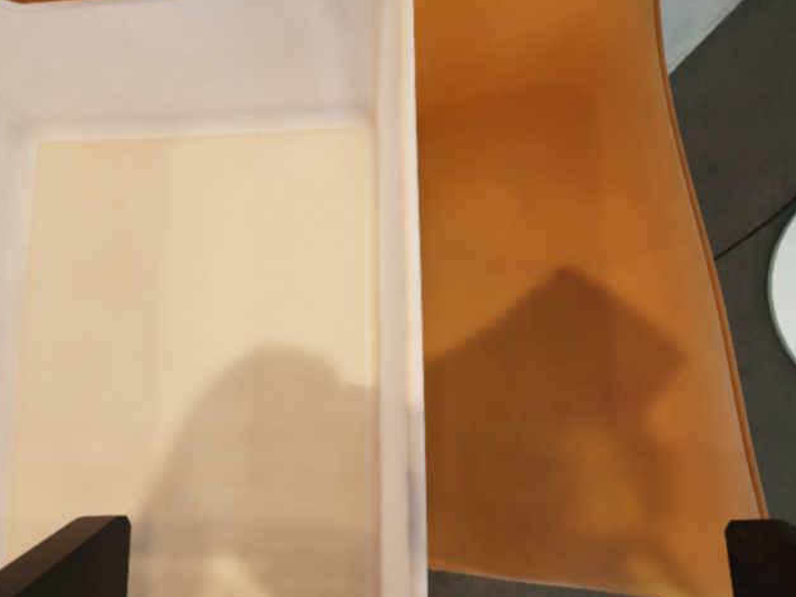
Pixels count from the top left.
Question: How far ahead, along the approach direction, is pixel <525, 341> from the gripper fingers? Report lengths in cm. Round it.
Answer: 16 cm

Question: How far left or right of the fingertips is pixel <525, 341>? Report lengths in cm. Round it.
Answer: Right by 9 cm

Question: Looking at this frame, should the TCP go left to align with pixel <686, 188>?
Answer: No

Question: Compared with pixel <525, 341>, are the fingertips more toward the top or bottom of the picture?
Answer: Bottom

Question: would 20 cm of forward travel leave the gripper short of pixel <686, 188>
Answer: No

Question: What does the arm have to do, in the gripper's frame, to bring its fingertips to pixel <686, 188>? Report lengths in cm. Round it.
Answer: Right by 18 cm, up by 12 cm, forward by 14 cm

